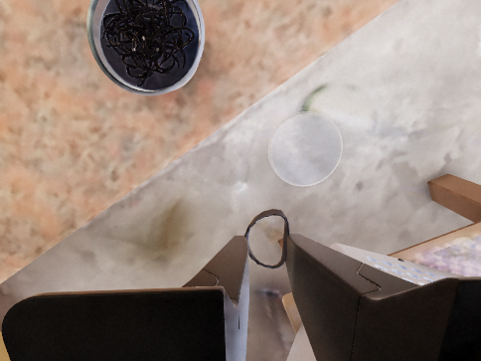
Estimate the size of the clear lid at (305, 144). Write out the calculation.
Real size ≈ 8.1 cm
Opposite edges: (305, 111), (305, 185)
Size in pixels = 185 − 111 = 74 px
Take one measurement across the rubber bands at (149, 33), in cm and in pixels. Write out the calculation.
Real size ≈ 6.9 cm
Opposite edges: (104, 57), (192, 12)
Size in pixels = √((192 − 104)² + (57 − 12)²) = 99 px
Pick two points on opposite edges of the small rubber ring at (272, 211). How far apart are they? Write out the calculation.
Real size ≈ 1.5 cm
Opposite edges: (244, 236), (287, 240)
Size in pixels = √((287 − 244)² + (240 − 236)²) = 43 px
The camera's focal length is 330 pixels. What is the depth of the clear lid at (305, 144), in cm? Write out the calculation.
Distance = focal length × real size / size in pixels = 330 × 8.1 / 74 = 36.1 cm
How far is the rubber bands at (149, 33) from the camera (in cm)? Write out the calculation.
Distance = focal length × real size / size in pixels = 330 × 6.9 / 99 = 23.0 cm
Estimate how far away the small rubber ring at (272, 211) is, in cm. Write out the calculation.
Distance = focal length × real size / size in pixels = 330 × 1.5 / 43 = 11.5 cm
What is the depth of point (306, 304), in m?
0.093
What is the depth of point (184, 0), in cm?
21.7
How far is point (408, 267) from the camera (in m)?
0.220
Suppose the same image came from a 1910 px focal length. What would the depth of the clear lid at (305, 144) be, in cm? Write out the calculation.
Distance = focal length × real size / size in pixels = 1910 × 8.1 / 74 = 209.1 cm
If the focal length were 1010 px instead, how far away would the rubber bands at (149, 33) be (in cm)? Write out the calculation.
Distance = focal length × real size / size in pixels = 1010 × 6.9 / 99 = 70.4 cm
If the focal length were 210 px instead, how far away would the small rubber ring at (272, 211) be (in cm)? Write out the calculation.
Distance = focal length × real size / size in pixels = 210 × 1.5 / 43 = 7.3 cm
